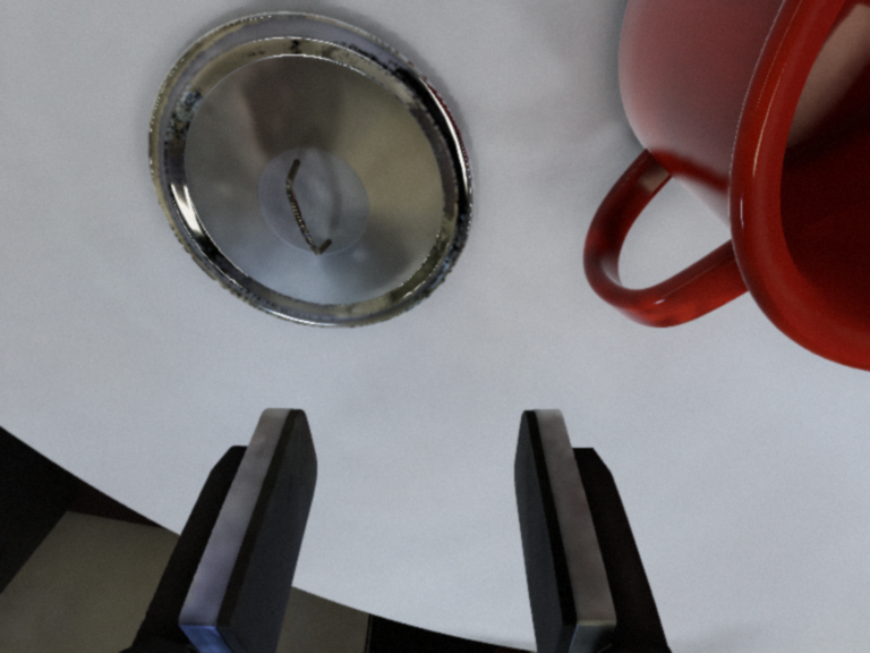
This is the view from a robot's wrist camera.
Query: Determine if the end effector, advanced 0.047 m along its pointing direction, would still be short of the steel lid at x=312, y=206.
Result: yep
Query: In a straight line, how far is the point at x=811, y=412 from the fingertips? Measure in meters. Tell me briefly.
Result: About 0.200 m straight-line.
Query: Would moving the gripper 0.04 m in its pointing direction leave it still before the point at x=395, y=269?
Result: yep
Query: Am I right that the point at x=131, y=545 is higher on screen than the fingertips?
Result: Nope.
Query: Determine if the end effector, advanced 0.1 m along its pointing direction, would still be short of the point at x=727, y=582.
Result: nope
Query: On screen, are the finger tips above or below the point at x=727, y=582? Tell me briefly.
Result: The finger tips appear above the point at x=727, y=582 in the image.
